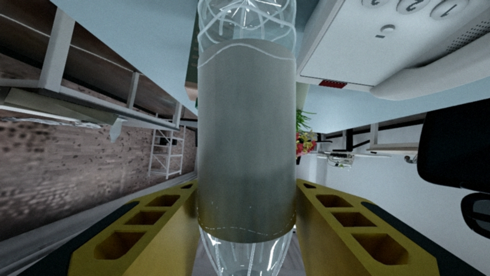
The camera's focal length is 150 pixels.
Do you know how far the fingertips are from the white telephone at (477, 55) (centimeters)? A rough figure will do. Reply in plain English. The separation between the fingertips and the white telephone at (477, 55) measures 20 cm.
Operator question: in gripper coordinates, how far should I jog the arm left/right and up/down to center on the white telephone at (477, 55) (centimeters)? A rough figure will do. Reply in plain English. To center the white telephone at (477, 55) on the tool axis, the gripper moves 18 cm right and 7 cm up.
